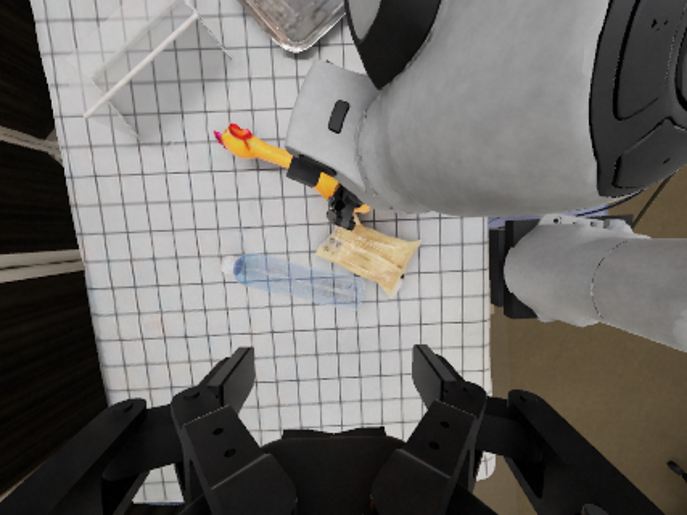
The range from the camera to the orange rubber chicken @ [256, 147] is 14.7 inches.
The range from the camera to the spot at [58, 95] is 16.6 inches.
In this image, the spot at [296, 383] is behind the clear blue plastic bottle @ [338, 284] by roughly 2.9 inches.
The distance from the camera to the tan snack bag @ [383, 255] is 16.2 inches.
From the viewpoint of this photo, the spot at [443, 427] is 2.7 inches away.
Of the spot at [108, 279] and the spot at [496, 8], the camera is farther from the spot at [108, 279].
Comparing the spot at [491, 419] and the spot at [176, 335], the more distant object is the spot at [176, 335].
